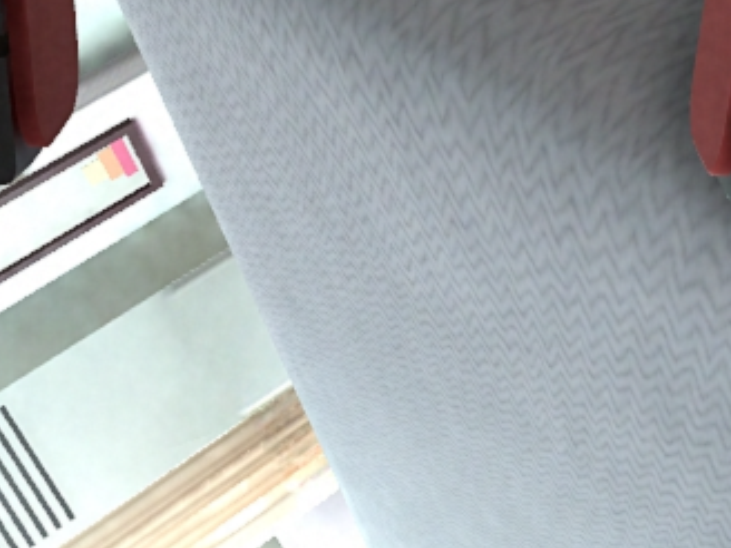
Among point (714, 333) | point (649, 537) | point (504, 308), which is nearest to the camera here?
point (714, 333)

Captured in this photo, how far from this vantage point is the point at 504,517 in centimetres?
40.2

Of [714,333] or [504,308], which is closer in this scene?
[714,333]

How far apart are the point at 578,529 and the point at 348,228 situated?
0.449 ft

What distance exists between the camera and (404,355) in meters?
0.338

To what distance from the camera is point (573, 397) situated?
0.864ft

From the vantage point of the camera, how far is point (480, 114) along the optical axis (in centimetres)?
19.5

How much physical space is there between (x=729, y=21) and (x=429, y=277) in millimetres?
146

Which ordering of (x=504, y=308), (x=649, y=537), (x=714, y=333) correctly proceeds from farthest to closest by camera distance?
(x=649, y=537), (x=504, y=308), (x=714, y=333)

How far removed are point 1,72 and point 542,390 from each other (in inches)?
7.21

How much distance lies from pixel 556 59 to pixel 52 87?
8.9 centimetres

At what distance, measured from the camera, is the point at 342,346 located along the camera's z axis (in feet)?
1.262

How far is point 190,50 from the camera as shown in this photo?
27.0 cm

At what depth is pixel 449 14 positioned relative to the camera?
0.192 m

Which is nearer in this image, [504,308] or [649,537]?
[504,308]

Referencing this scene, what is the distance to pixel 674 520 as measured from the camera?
0.912ft

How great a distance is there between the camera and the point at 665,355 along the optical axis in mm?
212

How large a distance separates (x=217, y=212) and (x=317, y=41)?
16.8cm

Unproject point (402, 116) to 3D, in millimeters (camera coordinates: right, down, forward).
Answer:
(8, -34, 214)

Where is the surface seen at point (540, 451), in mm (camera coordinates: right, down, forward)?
(53, 54, 313)

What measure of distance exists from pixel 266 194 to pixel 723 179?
7.56 inches

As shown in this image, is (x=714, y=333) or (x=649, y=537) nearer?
(x=714, y=333)

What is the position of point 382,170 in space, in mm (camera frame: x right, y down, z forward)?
(4, -25, 242)
